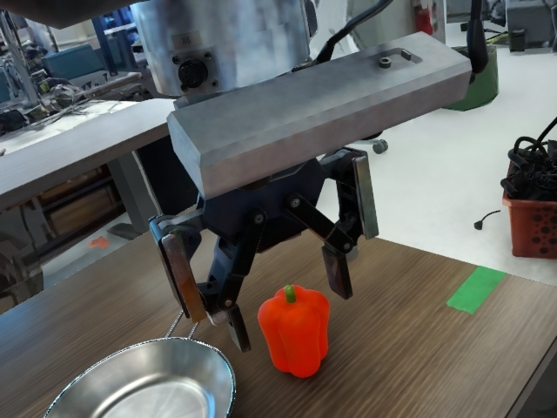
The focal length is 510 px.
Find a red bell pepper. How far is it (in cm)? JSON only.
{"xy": [292, 306], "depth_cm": 35.0}
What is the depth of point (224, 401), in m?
0.344
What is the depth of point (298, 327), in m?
0.339
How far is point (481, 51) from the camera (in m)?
0.237
